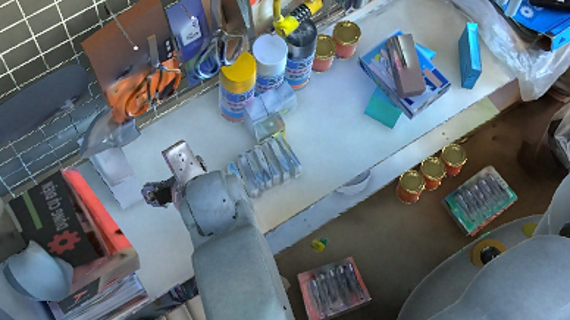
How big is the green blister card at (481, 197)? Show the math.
True span ≈ 14.9 cm
Opposite edges: (454, 220), (503, 180)
Span in the image = sqrt((503 - 454)^2 + (220 - 180)^2) = 63 px
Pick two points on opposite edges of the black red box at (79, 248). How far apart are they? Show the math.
True span ≈ 20.0 cm
Opposite edges: (39, 183), (104, 289)
Span in the image = sqrt((104 - 39)^2 + (289 - 183)^2) = 124 px
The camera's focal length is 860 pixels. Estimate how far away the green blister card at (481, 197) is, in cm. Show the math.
Depth = focal length * true span / span in the image = 860 * 14.9 / 63 = 203.4 cm
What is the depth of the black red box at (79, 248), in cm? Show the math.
Depth = focal length * true span / span in the image = 860 * 20.0 / 124 = 138.7 cm
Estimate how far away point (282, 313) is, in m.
1.02
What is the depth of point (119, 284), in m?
1.42
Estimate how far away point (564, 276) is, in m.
0.94
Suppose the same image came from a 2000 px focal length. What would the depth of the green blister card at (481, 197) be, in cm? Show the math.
Depth = focal length * true span / span in the image = 2000 * 14.9 / 63 = 473.0 cm
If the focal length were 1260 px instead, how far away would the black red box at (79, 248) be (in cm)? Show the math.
Depth = focal length * true span / span in the image = 1260 * 20.0 / 124 = 203.2 cm
